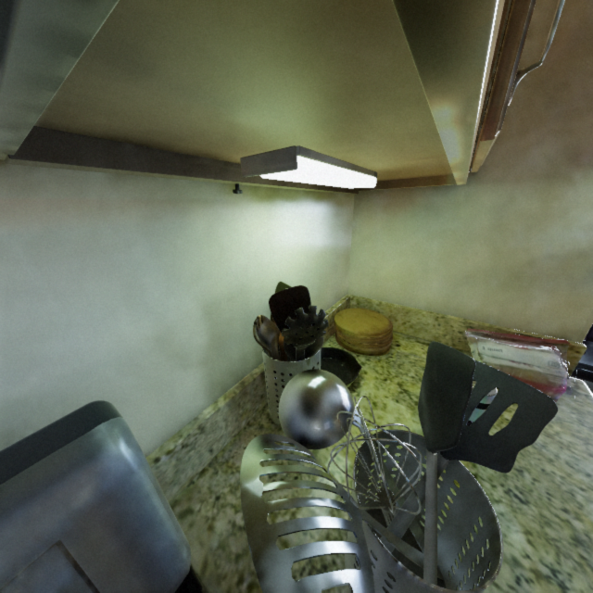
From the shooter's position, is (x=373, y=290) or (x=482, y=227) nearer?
(x=482, y=227)

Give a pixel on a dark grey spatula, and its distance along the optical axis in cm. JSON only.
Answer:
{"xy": [443, 433], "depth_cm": 20.9}

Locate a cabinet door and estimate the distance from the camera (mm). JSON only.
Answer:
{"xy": [519, 9], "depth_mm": 224}

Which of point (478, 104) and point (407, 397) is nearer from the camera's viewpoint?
point (478, 104)

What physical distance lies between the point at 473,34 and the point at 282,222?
42.9cm

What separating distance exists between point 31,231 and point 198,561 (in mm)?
438

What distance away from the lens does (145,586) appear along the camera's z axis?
17.1 centimetres

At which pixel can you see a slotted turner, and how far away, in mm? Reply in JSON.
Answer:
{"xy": [529, 400], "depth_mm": 223}

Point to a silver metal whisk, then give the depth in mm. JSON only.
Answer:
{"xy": [384, 495], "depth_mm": 242}

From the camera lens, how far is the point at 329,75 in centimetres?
11.8

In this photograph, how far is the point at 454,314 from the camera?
679mm

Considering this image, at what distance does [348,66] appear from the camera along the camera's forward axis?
0.111m

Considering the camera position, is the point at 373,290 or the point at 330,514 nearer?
the point at 330,514

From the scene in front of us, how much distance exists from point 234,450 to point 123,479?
0.309 meters

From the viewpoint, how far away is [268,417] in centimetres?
48.3

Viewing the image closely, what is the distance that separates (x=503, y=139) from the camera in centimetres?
50.4

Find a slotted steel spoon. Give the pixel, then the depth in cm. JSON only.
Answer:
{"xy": [257, 511], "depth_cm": 12.8}

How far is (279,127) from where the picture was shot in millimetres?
192

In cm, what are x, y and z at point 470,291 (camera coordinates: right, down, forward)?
(51.2, -1.5, 63.6)

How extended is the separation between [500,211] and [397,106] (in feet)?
1.942

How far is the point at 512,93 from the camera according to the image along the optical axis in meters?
0.255

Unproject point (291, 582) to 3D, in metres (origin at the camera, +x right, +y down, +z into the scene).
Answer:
(-0.003, 0.142, 0.107)
